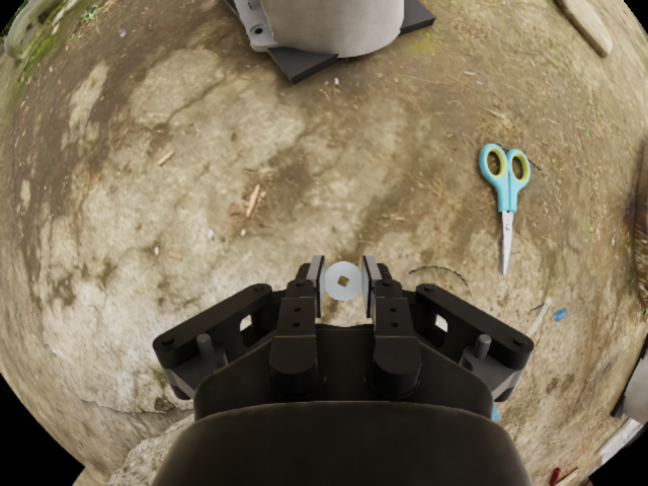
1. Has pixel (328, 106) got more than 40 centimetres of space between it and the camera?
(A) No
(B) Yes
(A)
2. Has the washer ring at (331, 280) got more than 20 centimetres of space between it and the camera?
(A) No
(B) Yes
(A)
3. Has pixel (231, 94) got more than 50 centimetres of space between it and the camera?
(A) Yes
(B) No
(B)
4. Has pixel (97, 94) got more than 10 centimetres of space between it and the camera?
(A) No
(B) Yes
(B)
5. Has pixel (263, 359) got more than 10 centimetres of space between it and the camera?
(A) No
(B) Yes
(A)
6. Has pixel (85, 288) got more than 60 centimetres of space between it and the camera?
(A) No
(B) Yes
(A)
